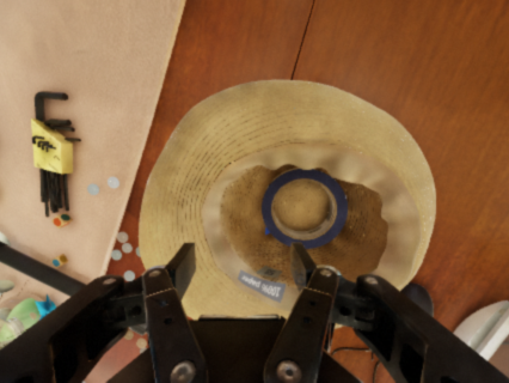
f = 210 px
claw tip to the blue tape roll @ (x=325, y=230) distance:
16cm
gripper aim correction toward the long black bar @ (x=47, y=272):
Left 33cm; down 12cm
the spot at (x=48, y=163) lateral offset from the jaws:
Left 30cm
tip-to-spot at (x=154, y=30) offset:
Left 12cm; up 24cm; forward 17cm
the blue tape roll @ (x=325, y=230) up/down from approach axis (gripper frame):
Down 3cm
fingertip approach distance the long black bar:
18cm
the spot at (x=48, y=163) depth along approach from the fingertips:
18cm
